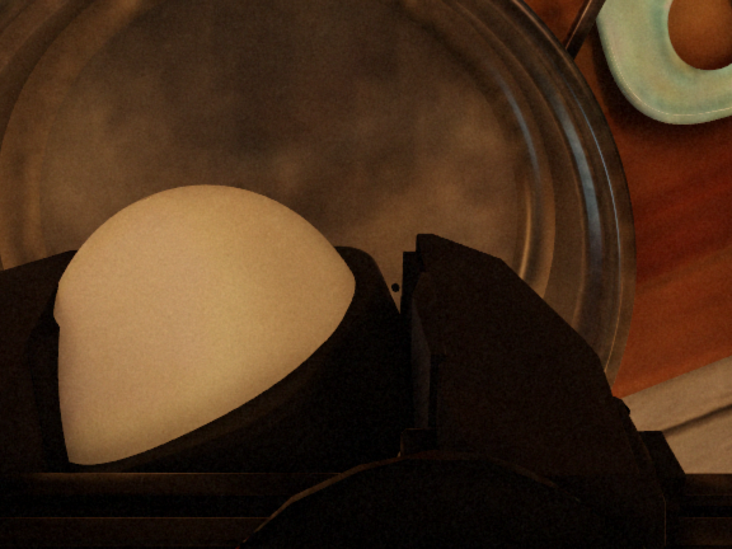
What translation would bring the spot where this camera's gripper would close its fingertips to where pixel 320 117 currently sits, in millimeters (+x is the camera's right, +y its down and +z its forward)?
(6, -31, 30)

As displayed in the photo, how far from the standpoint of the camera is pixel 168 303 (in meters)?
0.094

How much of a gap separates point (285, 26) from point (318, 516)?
0.097 metres

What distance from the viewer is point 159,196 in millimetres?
105

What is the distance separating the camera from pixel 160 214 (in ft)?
0.330

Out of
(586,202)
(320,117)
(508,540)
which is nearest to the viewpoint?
(508,540)

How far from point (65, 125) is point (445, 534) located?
10.8 centimetres

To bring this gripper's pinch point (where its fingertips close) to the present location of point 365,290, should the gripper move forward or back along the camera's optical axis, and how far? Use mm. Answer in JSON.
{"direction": "back", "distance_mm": 23}

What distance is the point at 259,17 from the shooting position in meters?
0.147

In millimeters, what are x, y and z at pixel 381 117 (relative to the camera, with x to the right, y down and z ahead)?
(2, -23, 152)

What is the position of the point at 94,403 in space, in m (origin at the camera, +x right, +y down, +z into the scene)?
(-0.025, 0.012, 0.096)

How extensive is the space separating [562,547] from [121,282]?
0.050 m

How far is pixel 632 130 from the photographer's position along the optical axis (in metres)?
0.155

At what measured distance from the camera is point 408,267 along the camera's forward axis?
0.115 meters

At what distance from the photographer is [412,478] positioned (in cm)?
6.5

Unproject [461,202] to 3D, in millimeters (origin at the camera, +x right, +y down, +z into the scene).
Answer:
(15, -11, 157)

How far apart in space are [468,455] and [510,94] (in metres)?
0.094

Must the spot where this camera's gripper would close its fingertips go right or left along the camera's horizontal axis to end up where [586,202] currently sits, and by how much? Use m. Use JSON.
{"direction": "right", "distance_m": 0.042}

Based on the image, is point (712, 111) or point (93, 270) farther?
point (712, 111)

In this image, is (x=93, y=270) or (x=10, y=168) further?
(x=10, y=168)

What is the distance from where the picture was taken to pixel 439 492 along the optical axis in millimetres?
65

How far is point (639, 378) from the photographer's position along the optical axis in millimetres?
169

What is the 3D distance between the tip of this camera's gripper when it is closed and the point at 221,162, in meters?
0.041

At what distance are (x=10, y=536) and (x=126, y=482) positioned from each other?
0.010 m

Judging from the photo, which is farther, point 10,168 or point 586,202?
point 10,168

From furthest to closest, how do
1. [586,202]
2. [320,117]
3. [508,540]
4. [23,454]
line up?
[320,117] > [586,202] > [23,454] > [508,540]
